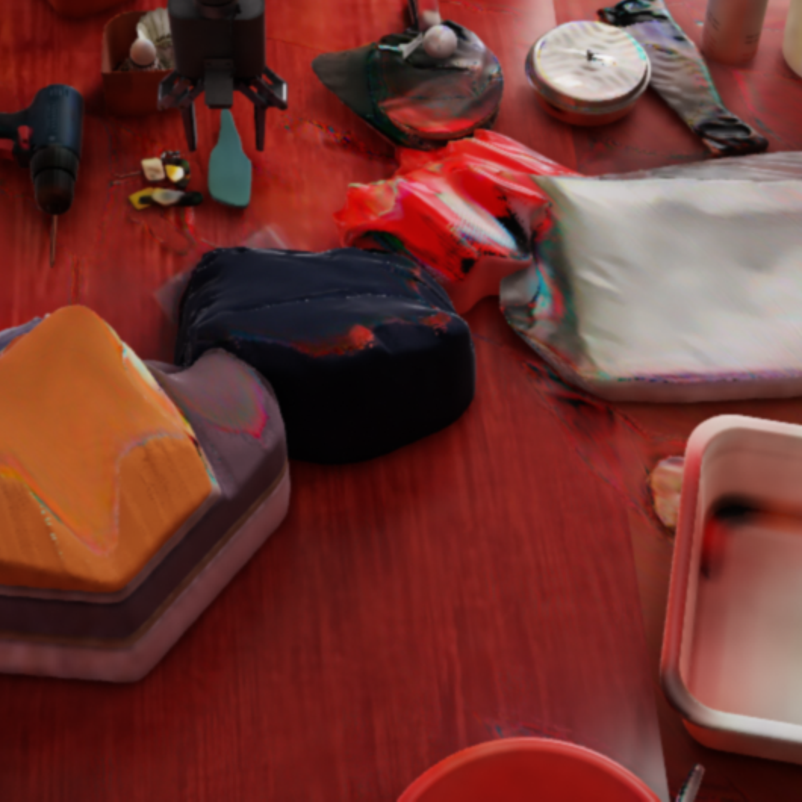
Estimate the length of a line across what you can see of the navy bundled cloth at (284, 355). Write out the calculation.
Actual span: about 29.0 cm
Edges: (174, 355), (475, 355)
Apparent span = 475 - 174 = 301 px
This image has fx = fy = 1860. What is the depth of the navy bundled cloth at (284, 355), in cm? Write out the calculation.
Depth = focal length * actual span / apparent span = 1860 * 29.0 / 301 = 179.2 cm
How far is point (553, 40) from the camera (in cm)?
208.8
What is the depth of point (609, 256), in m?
1.884
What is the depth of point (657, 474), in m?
1.770
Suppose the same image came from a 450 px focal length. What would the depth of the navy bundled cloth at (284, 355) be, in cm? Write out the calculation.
Depth = focal length * actual span / apparent span = 450 * 29.0 / 301 = 43.4 cm
